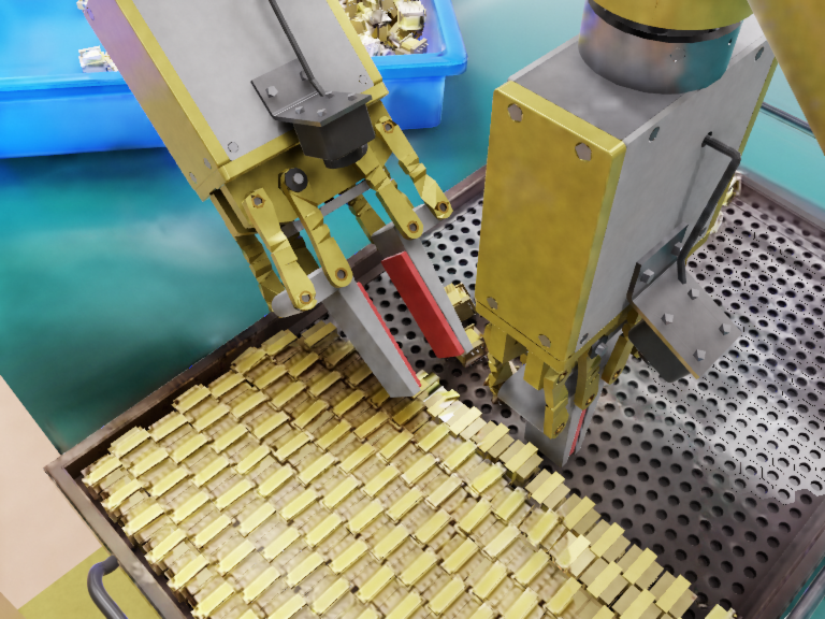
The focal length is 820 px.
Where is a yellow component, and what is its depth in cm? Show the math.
Position in the image: (247, 366)
Edge pixels: (242, 374), (264, 351)
Size in pixels = sqrt((264 - 242)**2 + (374 - 351)**2) = 32 px
True size ~ 1.7 cm
Distance = focal length * true size / size in pixels = 820 * 1.7 / 32 = 43.6 cm
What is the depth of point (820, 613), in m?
0.355
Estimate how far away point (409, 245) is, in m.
0.381
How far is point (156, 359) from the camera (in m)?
0.440
